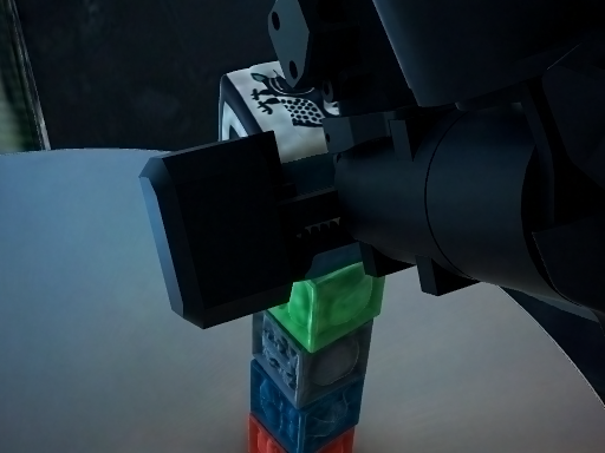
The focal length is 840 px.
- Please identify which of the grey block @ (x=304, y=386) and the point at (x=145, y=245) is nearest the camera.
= grey block @ (x=304, y=386)
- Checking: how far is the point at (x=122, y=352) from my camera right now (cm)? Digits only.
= 69.5
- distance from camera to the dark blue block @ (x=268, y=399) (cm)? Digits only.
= 55.4
